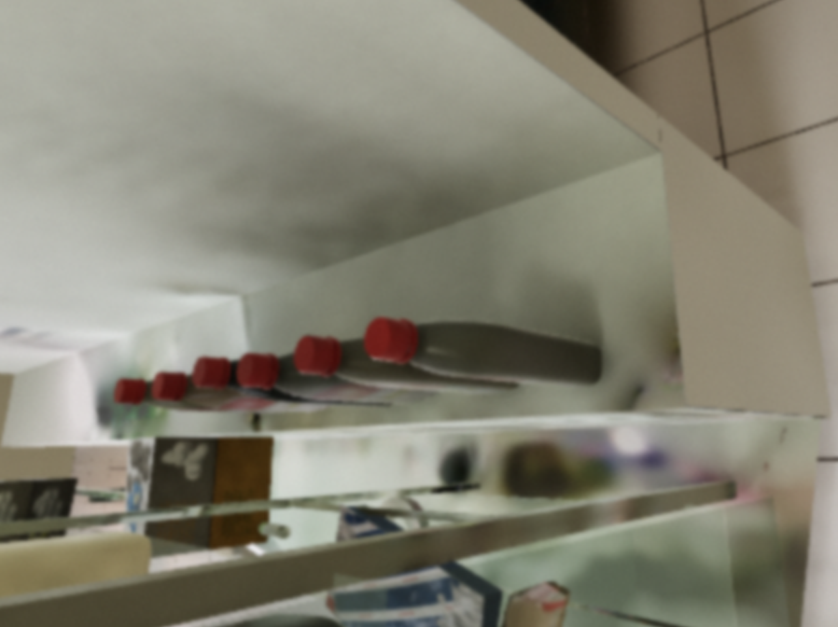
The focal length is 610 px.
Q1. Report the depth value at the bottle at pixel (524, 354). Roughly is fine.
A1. 23 in

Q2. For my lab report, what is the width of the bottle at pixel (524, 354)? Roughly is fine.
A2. 2 in

